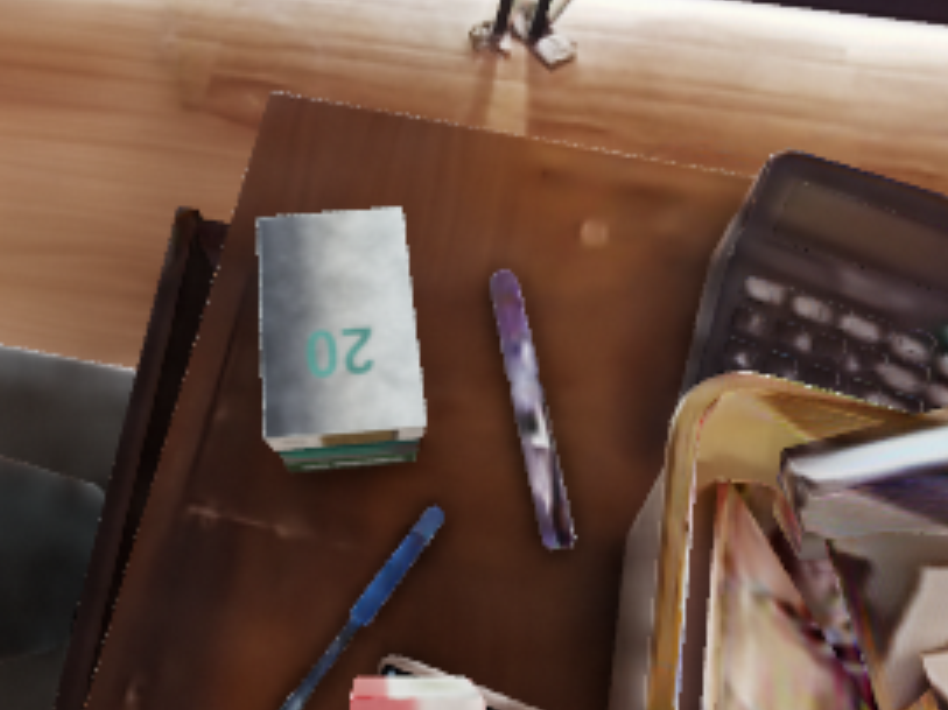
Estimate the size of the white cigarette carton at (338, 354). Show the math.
Physical size ≈ 8.7 cm
Edges: (326, 214), (346, 443)
Size in pixels = √((346 - 326)² + (443 - 214)²) = 230 px
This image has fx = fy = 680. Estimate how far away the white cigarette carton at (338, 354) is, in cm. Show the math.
Depth = focal length · physical size / size in pixels = 680 · 8.7 / 230 = 25.7 cm
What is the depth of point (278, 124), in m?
0.356
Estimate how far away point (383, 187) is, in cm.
34.3
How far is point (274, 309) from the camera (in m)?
0.247
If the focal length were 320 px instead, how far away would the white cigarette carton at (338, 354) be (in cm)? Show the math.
Depth = focal length · physical size / size in pixels = 320 · 8.7 / 230 = 12.1 cm
